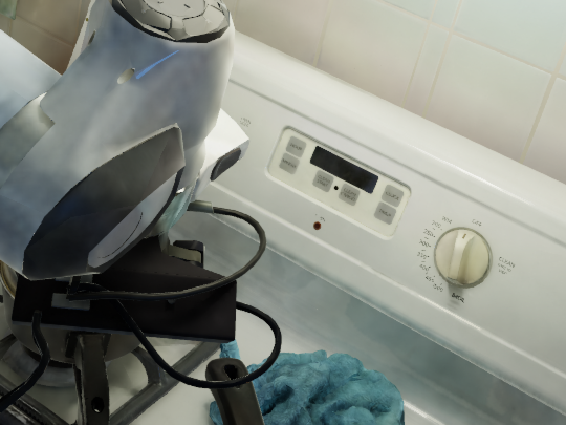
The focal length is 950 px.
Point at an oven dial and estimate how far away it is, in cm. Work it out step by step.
Location: (455, 255)
Edge pixels: (462, 229), (462, 285)
Size in pixels = 285 - 229 = 56 px
True size: about 5.0 cm
Distance = focal length * true size / size in pixels = 950 * 5.0 / 56 = 84.8 cm
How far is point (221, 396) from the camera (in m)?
0.73
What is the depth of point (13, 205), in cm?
45.9
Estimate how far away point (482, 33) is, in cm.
92.9
